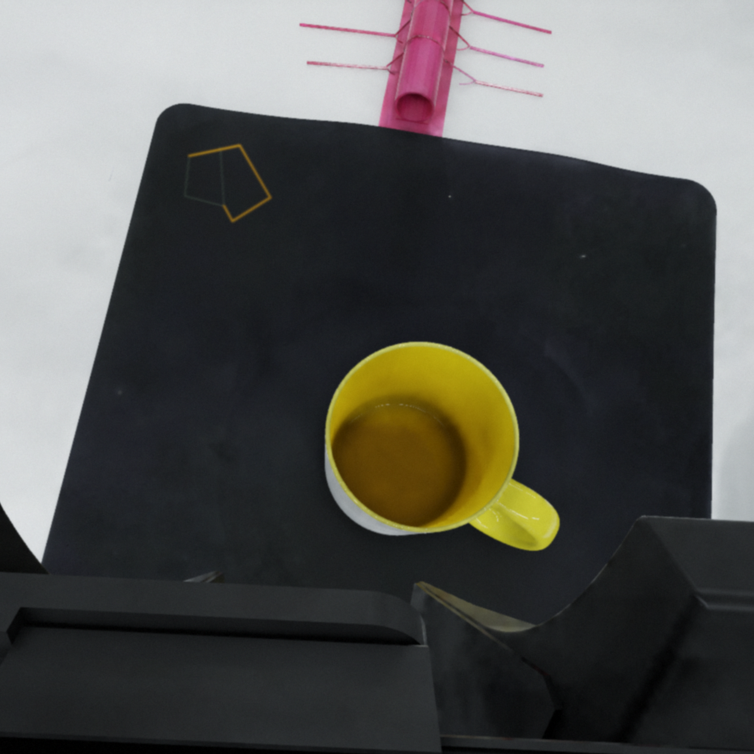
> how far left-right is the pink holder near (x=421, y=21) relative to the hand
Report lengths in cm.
5.2 cm to the right.
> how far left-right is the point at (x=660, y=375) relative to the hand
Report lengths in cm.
19.7 cm to the right.
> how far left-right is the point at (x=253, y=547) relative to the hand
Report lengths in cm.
4.5 cm to the left.
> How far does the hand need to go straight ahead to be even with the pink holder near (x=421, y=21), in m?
I'd say 0.343 m.
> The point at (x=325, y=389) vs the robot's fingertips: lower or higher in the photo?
In the photo, the point at (x=325, y=389) appears higher than the robot's fingertips.
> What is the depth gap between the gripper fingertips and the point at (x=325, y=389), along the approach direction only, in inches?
7.4 in ahead.
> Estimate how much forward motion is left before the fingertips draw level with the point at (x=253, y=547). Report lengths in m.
About 0.122 m, forward only.
